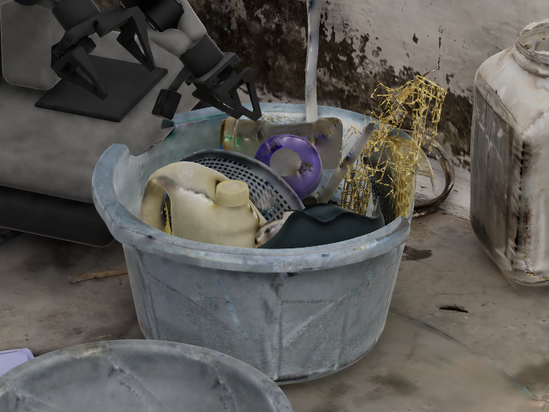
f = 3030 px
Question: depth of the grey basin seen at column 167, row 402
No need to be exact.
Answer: 429 cm

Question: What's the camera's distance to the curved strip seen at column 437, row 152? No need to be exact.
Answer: 505 cm

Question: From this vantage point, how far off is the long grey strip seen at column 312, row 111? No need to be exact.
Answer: 466 cm

